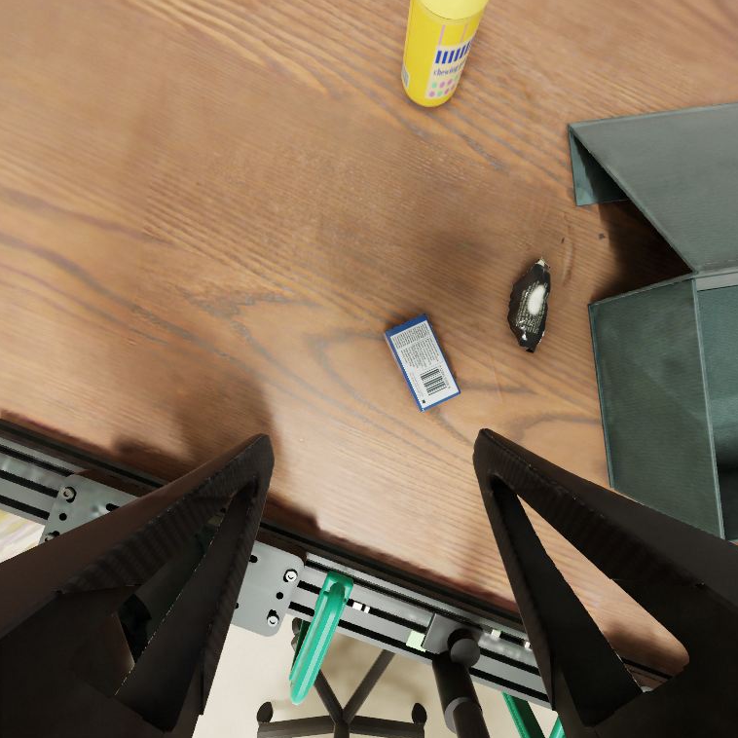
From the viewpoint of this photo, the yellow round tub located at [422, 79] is 8.3 inches away.
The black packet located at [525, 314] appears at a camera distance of 8.9 inches.
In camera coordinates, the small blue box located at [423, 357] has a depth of 8.6 inches.
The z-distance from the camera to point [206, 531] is 7.9 inches.
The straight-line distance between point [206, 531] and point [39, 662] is 8.3 inches.
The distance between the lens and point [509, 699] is 10.6 inches.
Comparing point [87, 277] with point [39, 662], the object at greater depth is point [87, 277].
